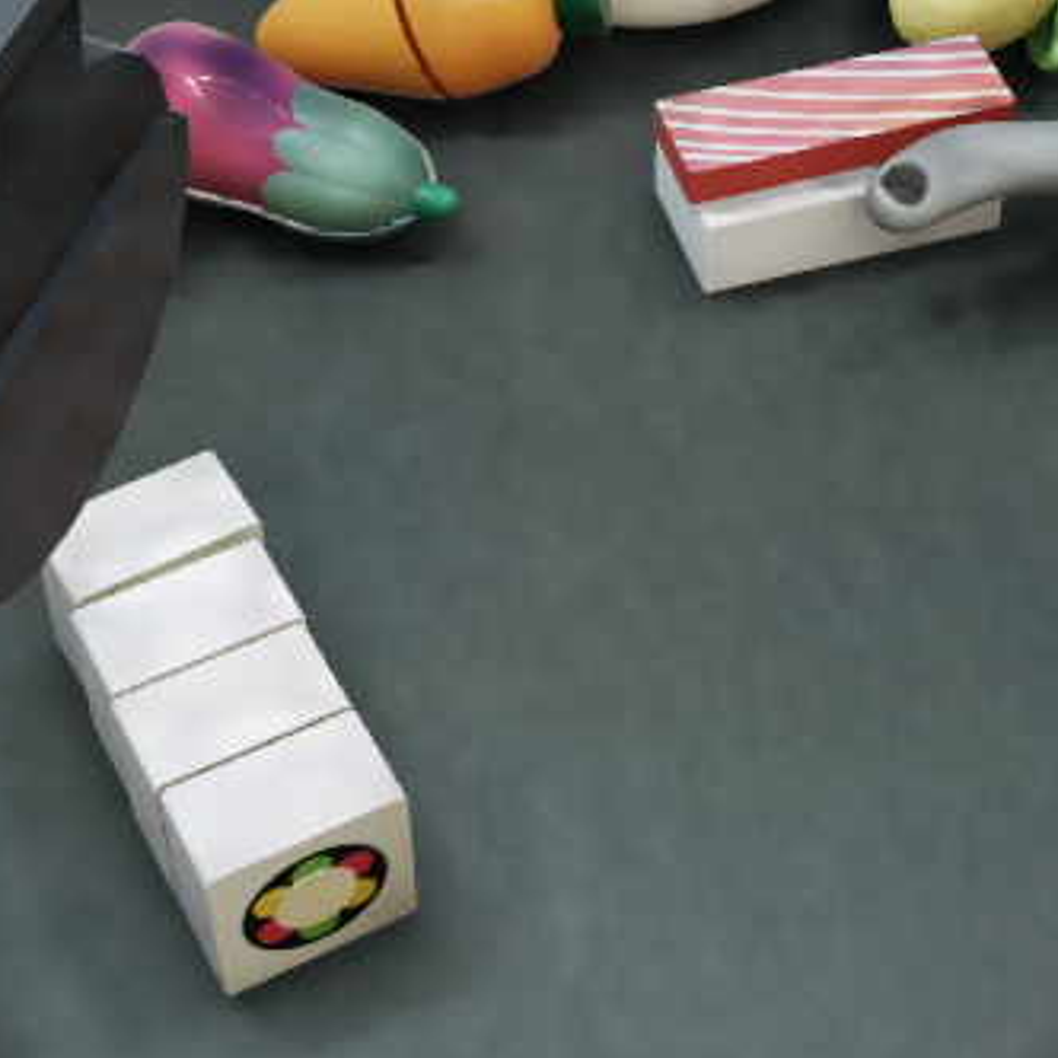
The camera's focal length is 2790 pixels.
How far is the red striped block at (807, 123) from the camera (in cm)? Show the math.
Physical size ≈ 8.0 cm
Opposite edges: (663, 155), (1003, 82)
Size in the image = √((1003 - 663)² + (155 - 82)²) = 348 px
Depth = focal length · physical size / size in the image = 2790 · 8.0 / 348 = 64.1 cm
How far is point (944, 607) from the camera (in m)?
0.57
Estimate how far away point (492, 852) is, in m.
0.52
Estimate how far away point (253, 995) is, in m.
0.50
